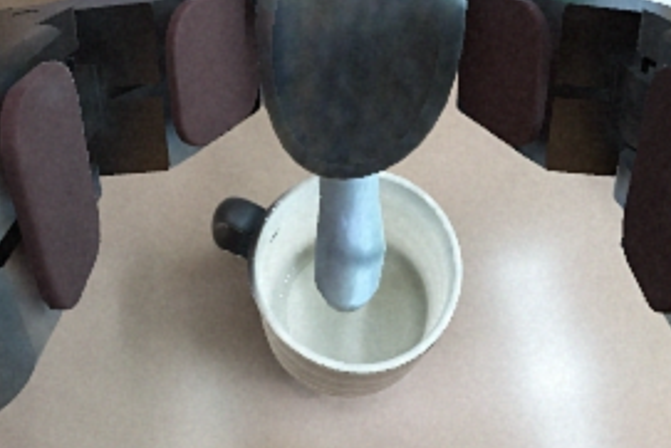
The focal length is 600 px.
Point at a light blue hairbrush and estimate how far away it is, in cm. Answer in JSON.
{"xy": [318, 25], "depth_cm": 12.2}
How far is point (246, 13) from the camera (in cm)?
12.4
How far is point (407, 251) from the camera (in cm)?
32.9
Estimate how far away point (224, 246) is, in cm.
30.2
